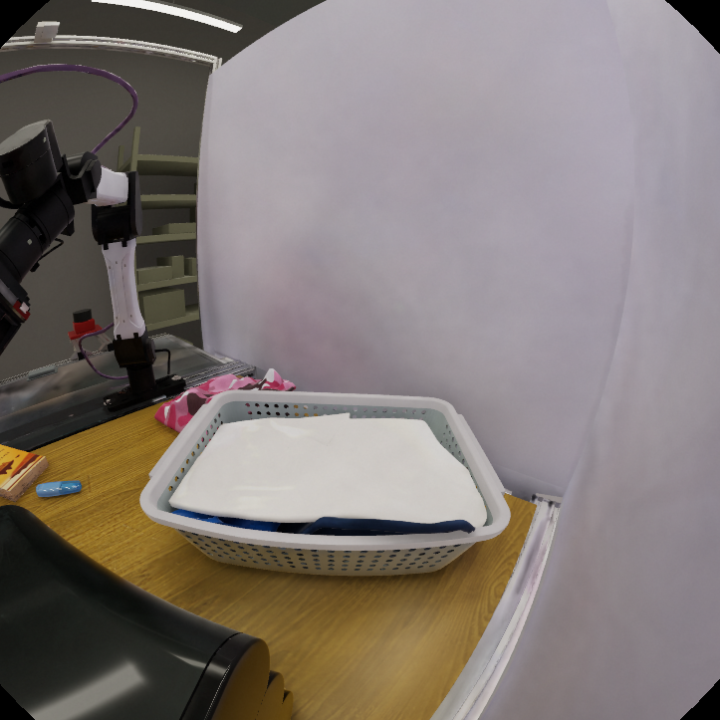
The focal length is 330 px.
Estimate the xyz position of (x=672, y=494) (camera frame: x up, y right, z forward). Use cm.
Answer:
(-5.6, 13.4, 8.7)

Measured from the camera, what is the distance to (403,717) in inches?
5.84

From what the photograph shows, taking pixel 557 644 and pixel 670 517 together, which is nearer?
pixel 670 517

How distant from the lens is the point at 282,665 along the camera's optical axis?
0.191 m

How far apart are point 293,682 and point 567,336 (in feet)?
1.601

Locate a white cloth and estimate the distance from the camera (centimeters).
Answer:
(353, 458), 34.0 centimeters

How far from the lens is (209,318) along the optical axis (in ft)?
3.093

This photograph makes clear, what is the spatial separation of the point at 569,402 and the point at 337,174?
53.4cm

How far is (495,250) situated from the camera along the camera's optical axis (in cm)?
40.9

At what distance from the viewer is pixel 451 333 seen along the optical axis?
1.582 ft

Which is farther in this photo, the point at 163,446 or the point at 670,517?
the point at 163,446

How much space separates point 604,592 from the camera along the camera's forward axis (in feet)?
0.355

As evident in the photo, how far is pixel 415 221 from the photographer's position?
18.53 inches

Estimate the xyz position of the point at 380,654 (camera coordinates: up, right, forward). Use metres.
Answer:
(-0.261, 0.019, 0.209)

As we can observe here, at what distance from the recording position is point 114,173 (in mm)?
361

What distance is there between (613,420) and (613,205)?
262mm

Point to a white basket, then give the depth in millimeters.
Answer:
[463, 439], 376 millimeters

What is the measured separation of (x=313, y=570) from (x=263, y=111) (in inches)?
34.72

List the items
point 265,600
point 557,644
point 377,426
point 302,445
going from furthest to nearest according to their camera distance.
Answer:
point 377,426
point 302,445
point 265,600
point 557,644
